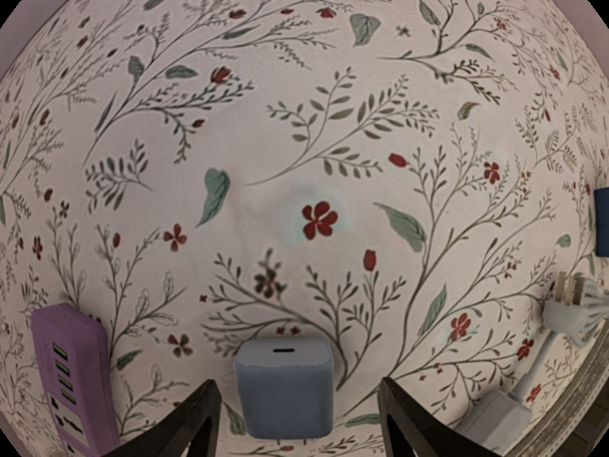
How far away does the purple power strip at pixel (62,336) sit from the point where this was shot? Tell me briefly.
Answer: The camera is 0.08 m from the purple power strip at pixel (62,336).
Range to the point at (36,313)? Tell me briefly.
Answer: Estimated at 0.07 m.
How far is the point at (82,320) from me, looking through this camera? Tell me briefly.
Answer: Somewhere near 0.10 m.
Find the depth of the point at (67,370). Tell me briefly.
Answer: I'd say 0.07 m.
